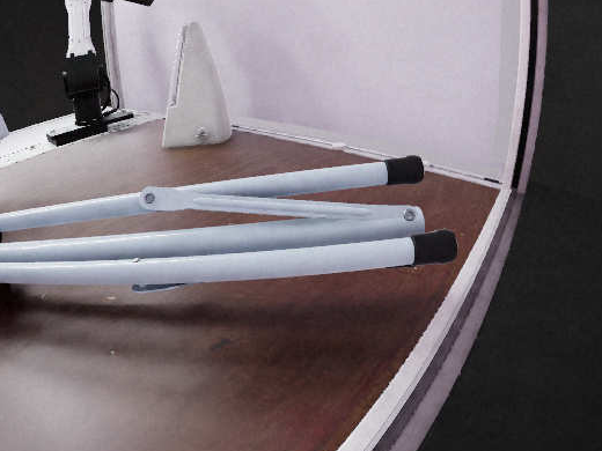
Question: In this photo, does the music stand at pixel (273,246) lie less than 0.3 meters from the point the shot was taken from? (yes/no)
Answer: Yes.

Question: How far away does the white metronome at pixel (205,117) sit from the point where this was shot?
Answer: Roughly 0.527 meters.

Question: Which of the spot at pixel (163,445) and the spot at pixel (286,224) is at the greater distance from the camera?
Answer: The spot at pixel (286,224).

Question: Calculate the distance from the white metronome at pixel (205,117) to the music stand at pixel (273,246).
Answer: Roughly 0.410 meters.

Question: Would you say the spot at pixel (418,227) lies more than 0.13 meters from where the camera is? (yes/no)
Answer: Yes.

